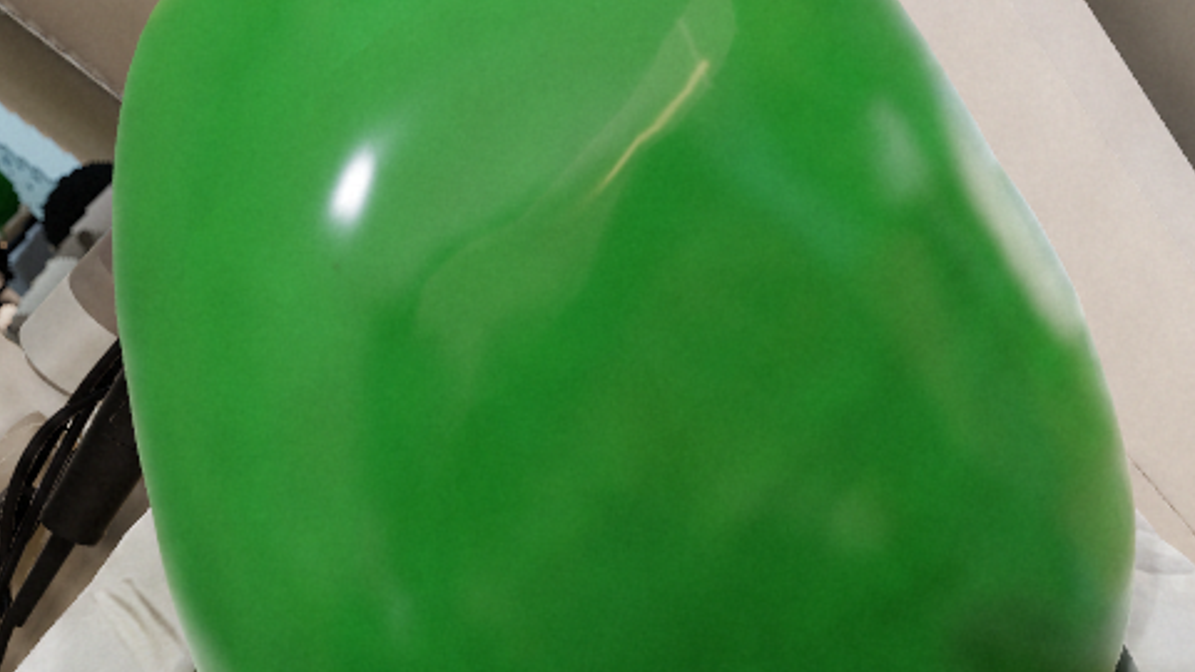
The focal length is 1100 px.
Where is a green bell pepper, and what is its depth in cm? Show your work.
Pixel: (690, 526)
Edge pixels: (151, 518), (1045, 236)
Size in the image = √((1045 - 151)² + (518 - 236)²) = 937 px
True size ≈ 5.5 cm
Distance from the camera = focal length · true size / size in the image = 1100 · 5.5 / 937 = 6.5 cm
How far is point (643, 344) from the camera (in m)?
0.059
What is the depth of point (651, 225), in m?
0.058
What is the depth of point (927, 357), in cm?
6.3
